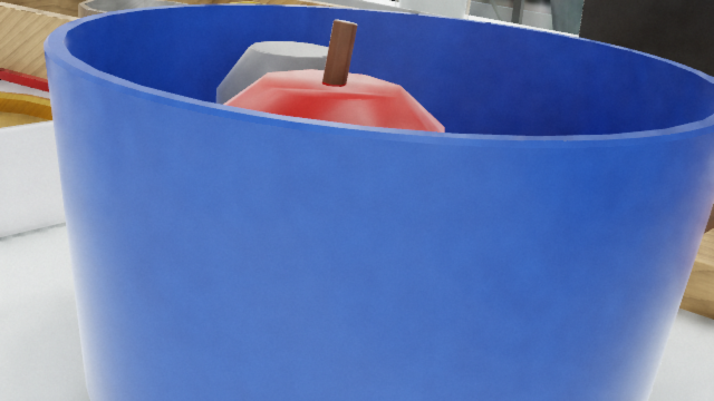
<question>Work out how far point x=305, y=301 is from the camera's viewpoint. (in inches)</question>
<answer>5.4 inches</answer>
<question>Tell me the distance from the camera to point x=471, y=121. (in inches)</question>
<answer>9.6 inches</answer>
<question>Which would the camera see as farther away: point x=588, y=111 or point x=502, y=236?</question>
<answer>point x=588, y=111</answer>
<question>I need the actual distance from point x=305, y=301 to point x=588, y=111, not the on-screen one. (in inches)</question>
<answer>4.3 inches</answer>
<question>Give the 3D distance separating point x=502, y=236 and point x=590, y=358. (in inches)</question>
<answer>1.2 inches</answer>
<question>Can you tell how far point x=134, y=319 is from the camera? (in inches)</question>
<answer>6.1 inches</answer>
<question>depth from camera for point x=590, y=358
(in inches)</question>
<answer>6.0 inches</answer>
<question>I want to know how far point x=369, y=322 is from point x=471, y=121. (in inches)</question>
<answer>4.5 inches</answer>
